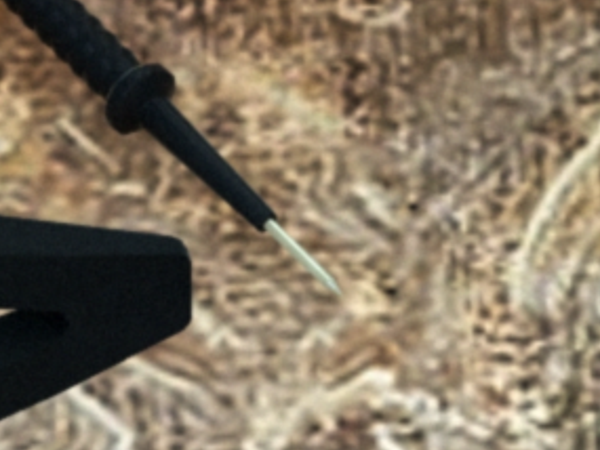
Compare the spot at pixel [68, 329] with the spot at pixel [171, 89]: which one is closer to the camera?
the spot at pixel [68, 329]
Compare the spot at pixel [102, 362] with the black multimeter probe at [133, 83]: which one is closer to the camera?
the spot at pixel [102, 362]
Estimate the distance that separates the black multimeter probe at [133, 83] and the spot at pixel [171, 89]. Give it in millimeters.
8 millimeters
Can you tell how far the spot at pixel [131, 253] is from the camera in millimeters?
532 millimeters
